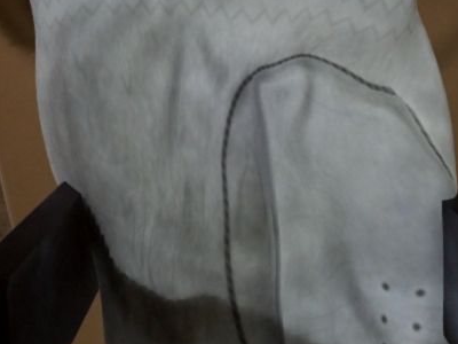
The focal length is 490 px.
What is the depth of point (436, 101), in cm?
8.2
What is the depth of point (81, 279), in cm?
8.0
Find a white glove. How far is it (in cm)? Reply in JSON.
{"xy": [261, 271], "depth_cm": 7.4}
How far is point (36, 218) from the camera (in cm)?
6.9
